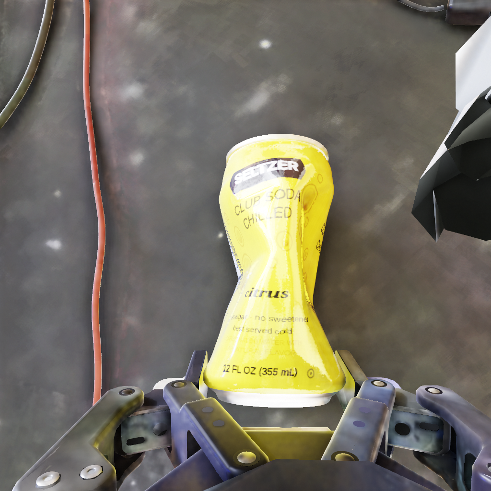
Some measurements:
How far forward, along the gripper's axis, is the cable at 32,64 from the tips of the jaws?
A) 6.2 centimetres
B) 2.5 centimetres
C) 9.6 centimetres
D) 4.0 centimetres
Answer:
A
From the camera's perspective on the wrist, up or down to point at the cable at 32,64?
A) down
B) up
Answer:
B
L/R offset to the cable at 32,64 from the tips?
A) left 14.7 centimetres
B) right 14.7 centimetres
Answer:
A
